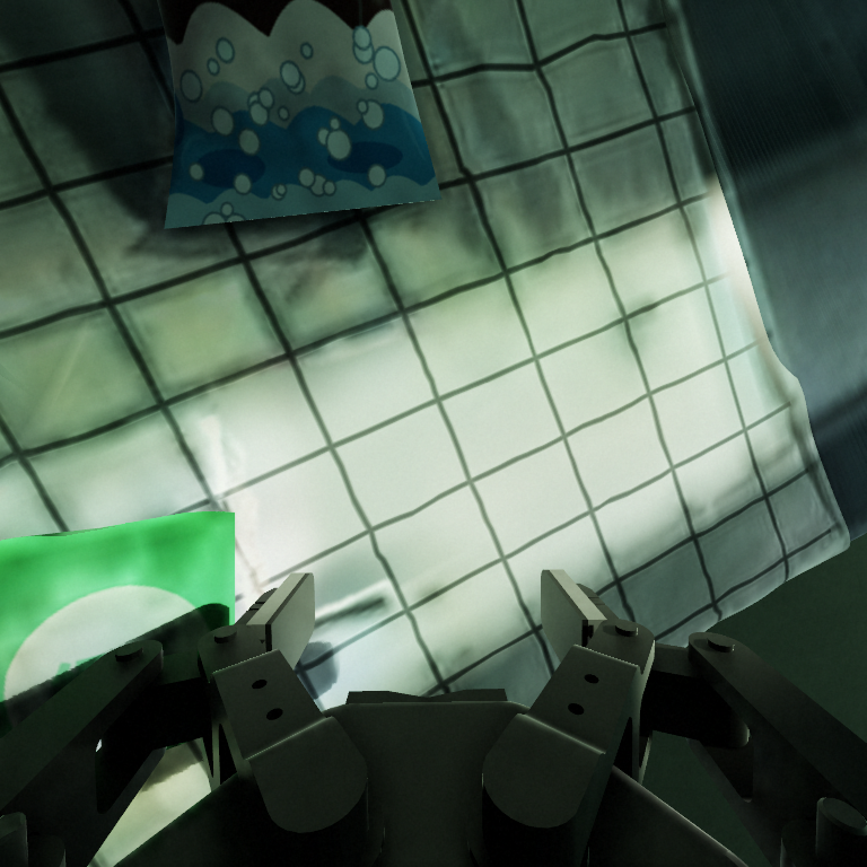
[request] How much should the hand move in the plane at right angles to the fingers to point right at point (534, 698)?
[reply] 0.049 meters right and 0.067 meters down
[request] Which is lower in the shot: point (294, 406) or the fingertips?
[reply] The fingertips
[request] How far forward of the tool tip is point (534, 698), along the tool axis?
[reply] 0.035 meters
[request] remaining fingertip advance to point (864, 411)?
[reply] 0.080 meters
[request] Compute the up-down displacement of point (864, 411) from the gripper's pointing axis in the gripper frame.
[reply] 0.067 meters up
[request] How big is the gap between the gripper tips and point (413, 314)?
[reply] 0.108 meters
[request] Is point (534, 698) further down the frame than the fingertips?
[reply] Yes
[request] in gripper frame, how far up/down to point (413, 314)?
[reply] 0.106 meters up
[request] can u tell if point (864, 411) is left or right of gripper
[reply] Right
